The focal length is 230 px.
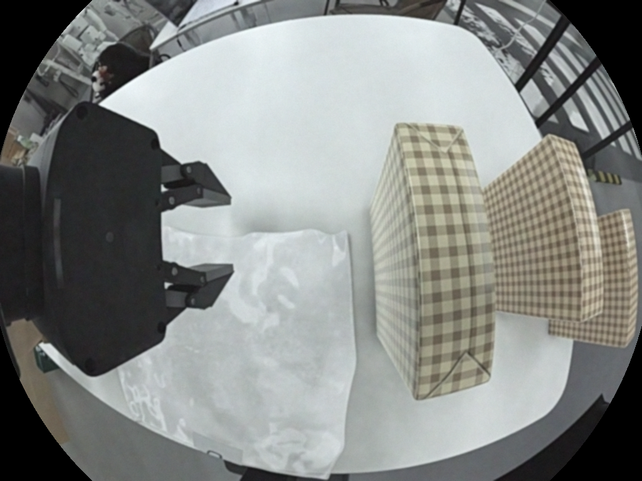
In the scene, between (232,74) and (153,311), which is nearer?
(153,311)

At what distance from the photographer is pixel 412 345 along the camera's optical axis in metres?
0.066

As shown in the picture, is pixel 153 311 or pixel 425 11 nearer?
pixel 153 311

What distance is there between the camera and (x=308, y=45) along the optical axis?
223 mm

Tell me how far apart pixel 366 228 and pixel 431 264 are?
11.0 cm

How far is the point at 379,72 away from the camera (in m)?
0.203

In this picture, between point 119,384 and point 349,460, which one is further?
point 119,384

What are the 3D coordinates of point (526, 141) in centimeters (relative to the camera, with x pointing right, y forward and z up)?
(23.9, 17.2, 11.5)

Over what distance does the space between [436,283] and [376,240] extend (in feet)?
0.279

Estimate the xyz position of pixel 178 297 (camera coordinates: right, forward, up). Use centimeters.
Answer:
(-7.4, 10.0, -3.0)

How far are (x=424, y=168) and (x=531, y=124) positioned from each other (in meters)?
0.283

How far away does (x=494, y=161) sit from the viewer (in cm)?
17.2

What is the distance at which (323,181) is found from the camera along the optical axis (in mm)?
184

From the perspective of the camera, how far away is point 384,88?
197 mm

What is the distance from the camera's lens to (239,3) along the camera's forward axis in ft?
1.509

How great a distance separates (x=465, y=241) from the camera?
6.4 centimetres

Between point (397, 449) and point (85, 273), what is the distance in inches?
9.50
